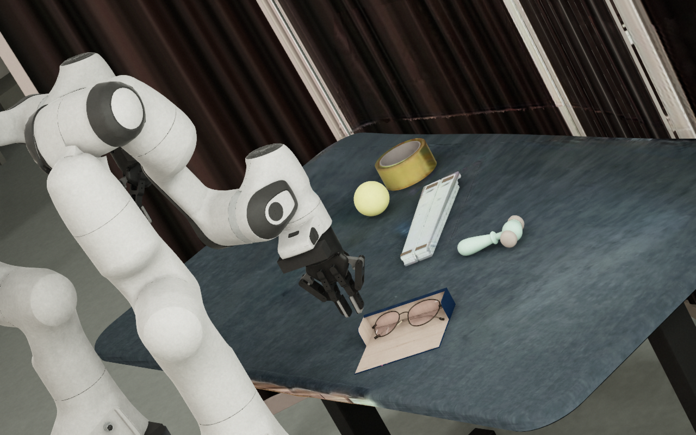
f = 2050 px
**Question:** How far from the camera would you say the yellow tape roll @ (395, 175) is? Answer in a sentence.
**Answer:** The distance between the lens and the yellow tape roll @ (395, 175) is 4.26 m.

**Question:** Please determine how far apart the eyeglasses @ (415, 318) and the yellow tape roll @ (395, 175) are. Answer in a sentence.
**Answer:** The vector from the eyeglasses @ (415, 318) to the yellow tape roll @ (395, 175) has a length of 0.68 m.

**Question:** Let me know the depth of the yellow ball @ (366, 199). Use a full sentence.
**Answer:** The distance from the camera to the yellow ball @ (366, 199) comes out to 4.17 m.

